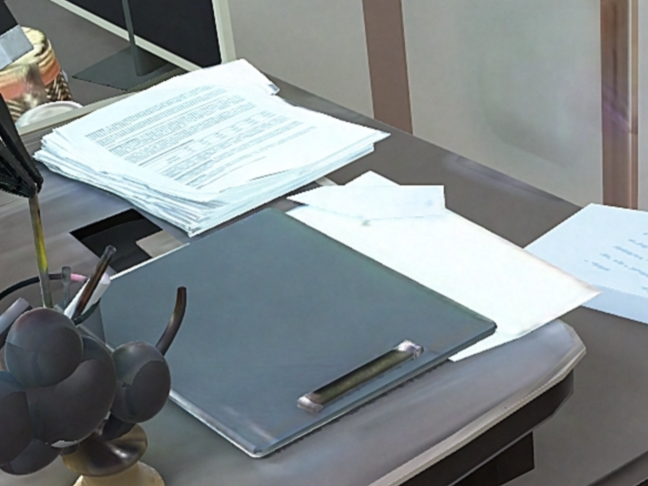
The camera sees the dark brown ornament at pixel (37, 414) at a depth of 92 centimeters.
The camera sees the spot at pixel (38, 95) at a depth of 174 centimeters.
A string stretched from the pencil at pixel (42, 271) to the dark brown ornament at pixel (37, 414) would measure 20 centimeters.
In this image, the depth of the pencil at pixel (42, 271) is roughly 110 centimeters.
The spot at pixel (140, 215) is at a depth of 149 centimeters.
The distance between the lens and the white rectangular block at pixel (586, 246) is 142 centimeters.
The z-distance from the camera to the spot at pixel (553, 411) is 112 centimeters.
Of the pair the spot at pixel (83, 228) and the spot at pixel (299, 274), the one farther out is the spot at pixel (83, 228).
